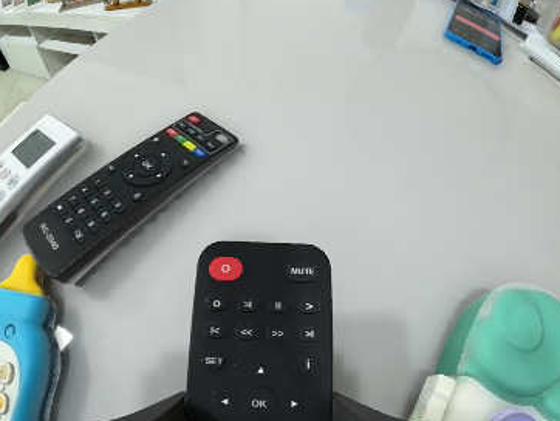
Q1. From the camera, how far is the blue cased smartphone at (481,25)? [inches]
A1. The distance from the camera to the blue cased smartphone at (481,25) is 14.3 inches.

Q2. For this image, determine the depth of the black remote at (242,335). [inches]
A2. The distance between the lens and the black remote at (242,335) is 3.3 inches.

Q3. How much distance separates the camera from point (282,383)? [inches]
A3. From the viewpoint of this photo, point (282,383) is 3.1 inches away.

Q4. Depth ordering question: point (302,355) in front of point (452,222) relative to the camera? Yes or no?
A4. Yes.

